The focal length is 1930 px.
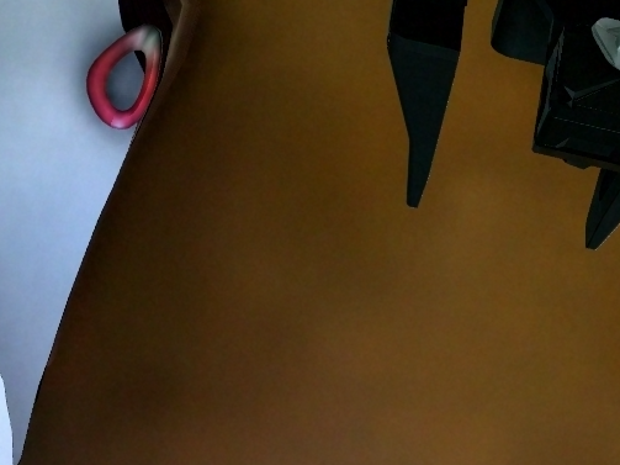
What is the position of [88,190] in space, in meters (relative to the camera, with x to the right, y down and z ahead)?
(-0.076, -0.014, 0.661)

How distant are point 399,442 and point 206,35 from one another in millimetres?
180

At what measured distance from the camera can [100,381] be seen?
0.750 metres

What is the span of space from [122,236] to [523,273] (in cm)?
15.9

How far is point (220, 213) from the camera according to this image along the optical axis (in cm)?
76.5

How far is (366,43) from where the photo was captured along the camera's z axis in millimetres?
781

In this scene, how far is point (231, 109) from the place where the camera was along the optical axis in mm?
772

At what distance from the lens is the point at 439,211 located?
77.1 centimetres

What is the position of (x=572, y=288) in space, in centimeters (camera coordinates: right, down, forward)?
(10.3, 2.2, 76.9)

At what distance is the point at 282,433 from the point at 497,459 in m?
0.084

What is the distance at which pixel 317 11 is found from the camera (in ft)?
2.565

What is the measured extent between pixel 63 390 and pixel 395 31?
0.275 metres

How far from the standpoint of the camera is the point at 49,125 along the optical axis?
66.4 centimetres

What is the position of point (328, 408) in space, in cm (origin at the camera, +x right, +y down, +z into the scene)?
(0.7, 6.9, 75.4)

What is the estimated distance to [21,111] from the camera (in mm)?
664

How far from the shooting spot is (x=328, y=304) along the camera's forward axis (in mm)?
761
